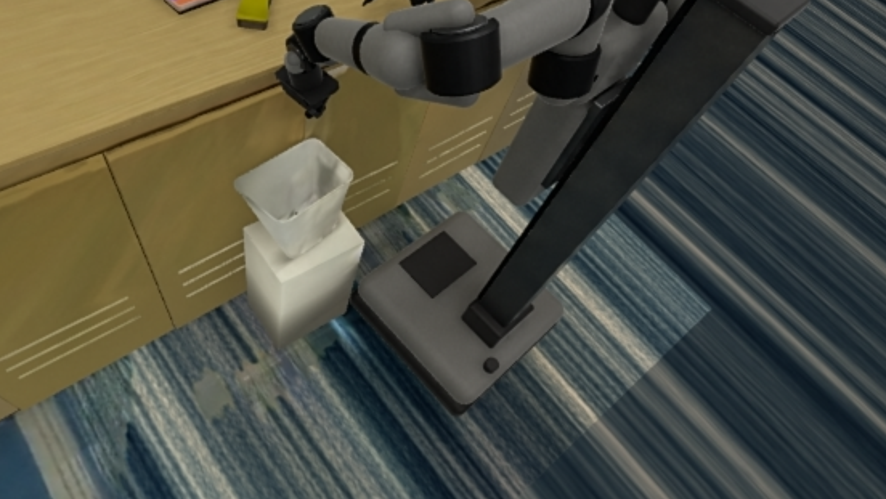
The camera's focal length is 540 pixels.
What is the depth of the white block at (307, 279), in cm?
155.6
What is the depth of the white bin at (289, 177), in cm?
124.6
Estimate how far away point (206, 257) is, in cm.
138.5
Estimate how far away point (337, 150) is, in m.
1.40
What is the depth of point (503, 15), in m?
0.60
